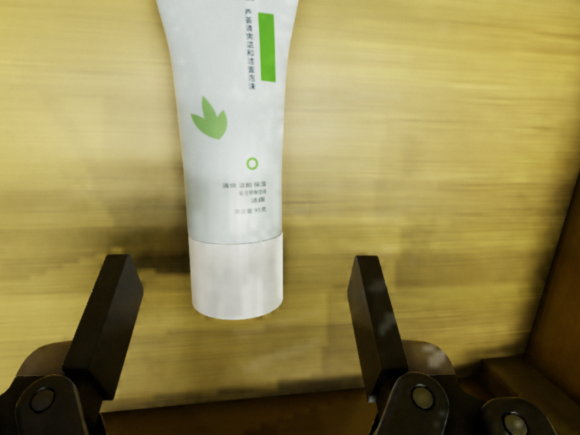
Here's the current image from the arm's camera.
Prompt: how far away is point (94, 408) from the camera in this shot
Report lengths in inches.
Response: about 3.8 in

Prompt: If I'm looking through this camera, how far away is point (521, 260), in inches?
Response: about 9.4 in

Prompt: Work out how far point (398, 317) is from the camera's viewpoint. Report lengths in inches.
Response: about 9.2 in

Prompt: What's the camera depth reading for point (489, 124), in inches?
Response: about 8.1 in

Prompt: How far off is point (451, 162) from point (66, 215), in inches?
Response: about 7.7 in

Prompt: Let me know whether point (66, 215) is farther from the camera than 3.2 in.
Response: yes

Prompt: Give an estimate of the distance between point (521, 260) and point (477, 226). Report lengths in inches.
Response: about 1.7 in

